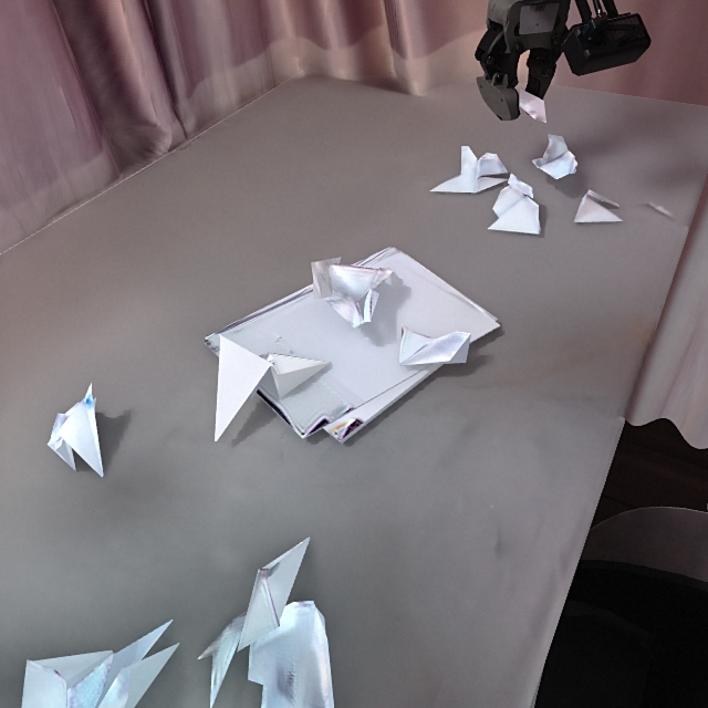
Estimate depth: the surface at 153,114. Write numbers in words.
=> eight hundred twenty-one millimetres
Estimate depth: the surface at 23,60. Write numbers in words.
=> six hundred seventy-one millimetres
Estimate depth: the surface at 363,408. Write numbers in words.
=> four hundred ninety-seven millimetres
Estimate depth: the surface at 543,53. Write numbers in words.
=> six hundred thirty-six millimetres
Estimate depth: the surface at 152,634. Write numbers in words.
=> three hundred seventy-three millimetres
